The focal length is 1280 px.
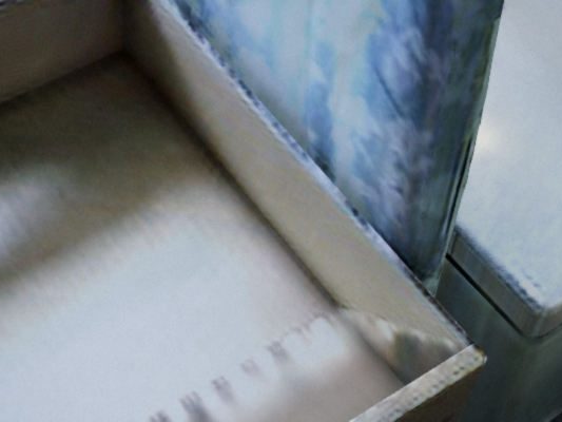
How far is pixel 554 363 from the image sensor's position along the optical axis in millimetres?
847

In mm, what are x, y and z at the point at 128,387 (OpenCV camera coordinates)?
(-85, 98, 713)

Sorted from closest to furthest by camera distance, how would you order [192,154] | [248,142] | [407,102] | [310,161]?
1. [407,102]
2. [310,161]
3. [248,142]
4. [192,154]

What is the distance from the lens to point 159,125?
2.689ft

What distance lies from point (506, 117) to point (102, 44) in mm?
270

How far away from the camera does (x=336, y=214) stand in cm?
70.0

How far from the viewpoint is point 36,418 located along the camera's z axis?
69.8 cm

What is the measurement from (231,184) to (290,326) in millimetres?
106

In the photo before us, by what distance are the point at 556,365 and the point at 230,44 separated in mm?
307

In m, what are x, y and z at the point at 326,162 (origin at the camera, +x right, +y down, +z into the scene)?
(0.026, -0.027, 0.724)

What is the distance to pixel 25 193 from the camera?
0.781 metres

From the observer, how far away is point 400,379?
73.0cm

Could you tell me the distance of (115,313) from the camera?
0.739m

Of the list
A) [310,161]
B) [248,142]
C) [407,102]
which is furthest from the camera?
[248,142]

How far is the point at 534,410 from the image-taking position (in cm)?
90.2

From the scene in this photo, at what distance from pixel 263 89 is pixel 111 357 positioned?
178mm

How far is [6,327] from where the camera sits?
2.388 ft

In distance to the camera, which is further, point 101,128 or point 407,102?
point 101,128

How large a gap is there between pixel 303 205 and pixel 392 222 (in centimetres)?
6.4

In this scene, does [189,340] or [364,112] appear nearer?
[364,112]

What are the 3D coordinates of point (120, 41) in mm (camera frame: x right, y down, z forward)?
(-105, -111, 843)

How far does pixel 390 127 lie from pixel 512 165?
0.195 m
